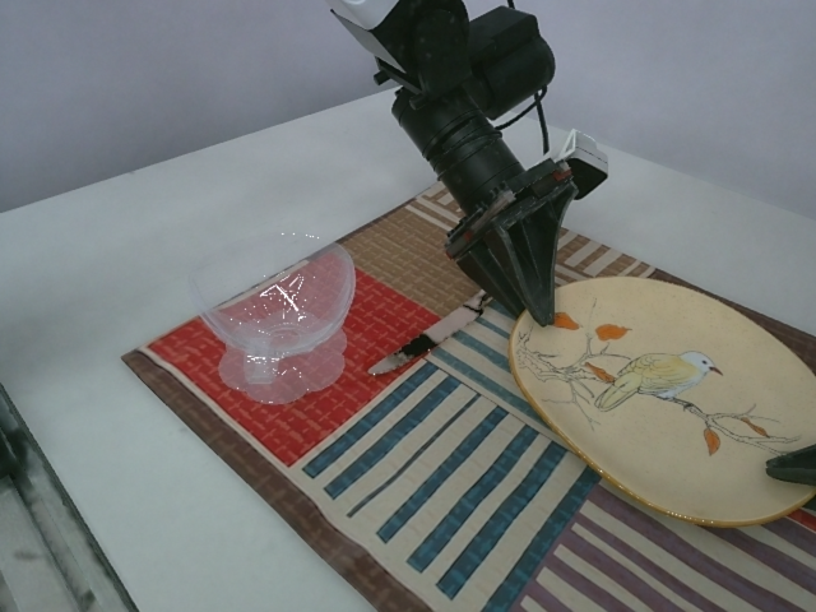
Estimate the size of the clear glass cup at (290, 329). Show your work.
Physical size ≈ 12.3 cm
Endpoints: (254, 236), (314, 391)
Size in pixels = √((314 - 254)² + (391 - 236)²) = 166 px
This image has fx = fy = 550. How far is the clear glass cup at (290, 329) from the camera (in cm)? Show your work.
Distance from the camera = focal length × physical size / size in pixels = 550 × 12.3 / 166 = 40.8 cm
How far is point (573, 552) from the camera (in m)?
0.309
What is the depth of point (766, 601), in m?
0.292
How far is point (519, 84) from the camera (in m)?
0.424
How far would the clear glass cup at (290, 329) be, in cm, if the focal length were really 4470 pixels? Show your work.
Distance from the camera = focal length × physical size / size in pixels = 4470 × 12.3 / 166 = 331.2 cm
